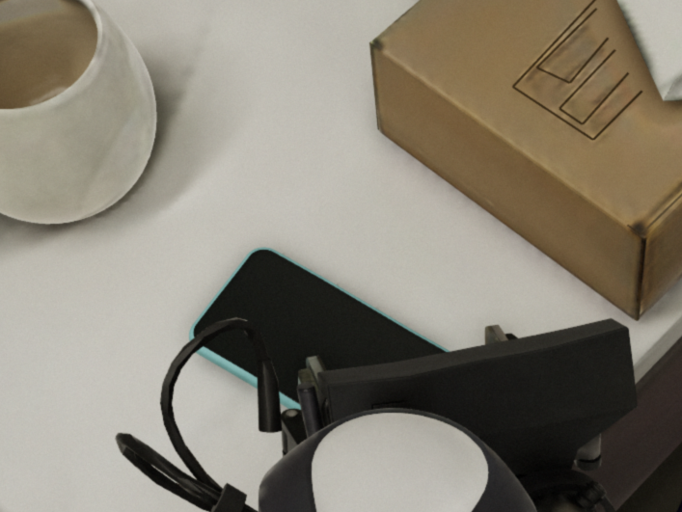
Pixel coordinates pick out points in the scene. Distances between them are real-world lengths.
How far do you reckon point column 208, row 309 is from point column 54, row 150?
around 11.3 cm
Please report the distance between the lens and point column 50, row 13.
around 112.6 cm
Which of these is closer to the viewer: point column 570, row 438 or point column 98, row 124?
point column 570, row 438
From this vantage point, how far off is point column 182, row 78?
around 117.6 cm
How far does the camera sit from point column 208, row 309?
around 108.2 cm
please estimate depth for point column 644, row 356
around 106.5 cm
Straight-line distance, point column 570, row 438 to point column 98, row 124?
around 31.9 cm
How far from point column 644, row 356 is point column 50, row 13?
around 36.3 cm
